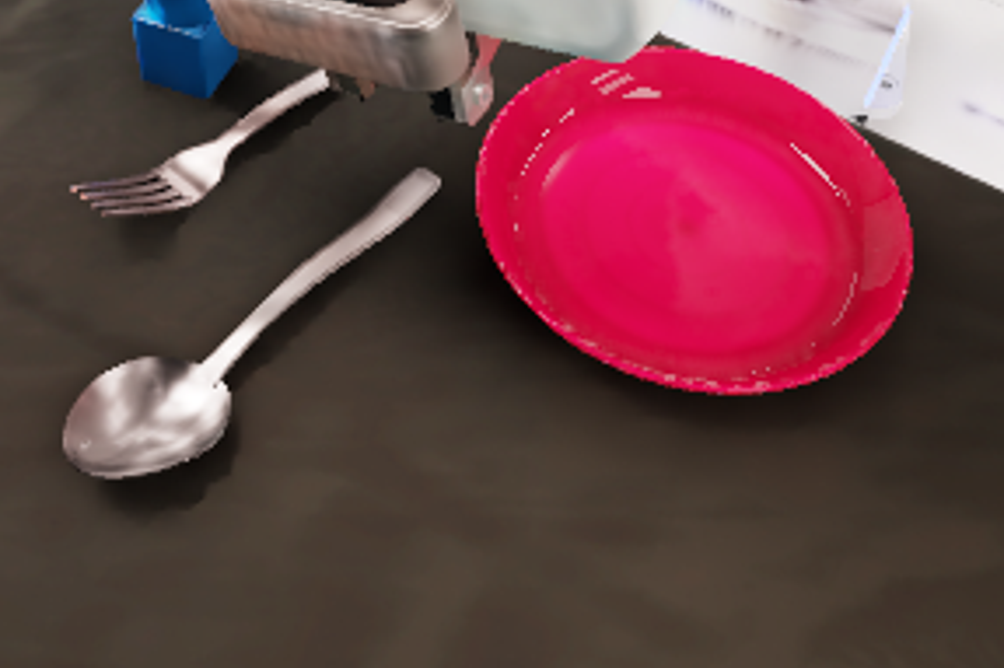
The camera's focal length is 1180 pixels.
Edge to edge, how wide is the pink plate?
185 mm
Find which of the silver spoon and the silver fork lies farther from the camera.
the silver fork
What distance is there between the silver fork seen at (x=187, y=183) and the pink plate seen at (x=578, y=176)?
164 mm
